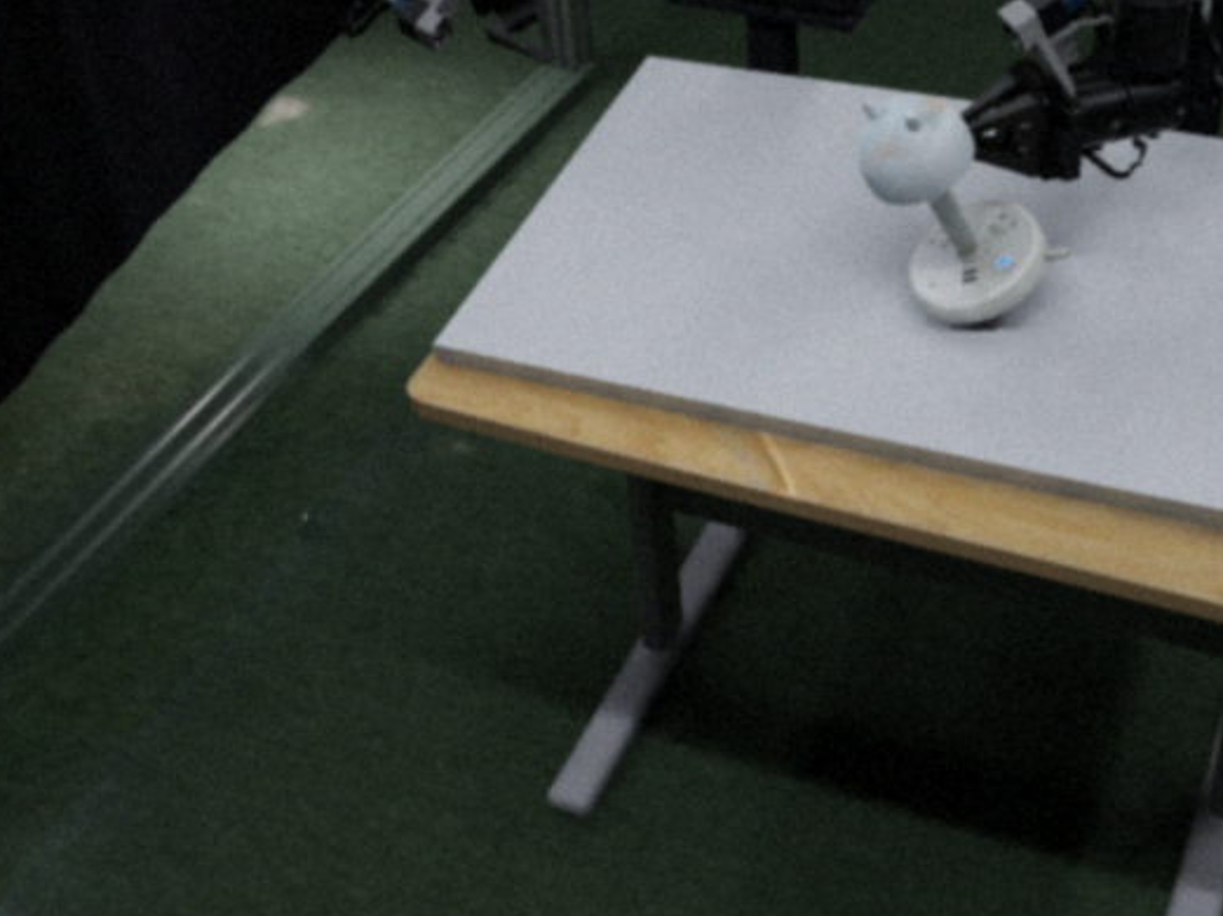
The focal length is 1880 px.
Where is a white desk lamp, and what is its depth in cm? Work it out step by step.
Position in the image: (977, 285)
Edges: (868, 117), (1016, 304)
Apparent span = sqrt((1016 - 868)^2 + (304 - 117)^2) = 238 px
Actual span ≈ 20.3 cm
Distance from the camera = focal length * actual span / apparent span = 1880 * 20.3 / 238 = 160.4 cm
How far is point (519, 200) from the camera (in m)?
2.80
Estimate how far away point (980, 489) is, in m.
1.46
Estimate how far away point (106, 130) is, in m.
2.65
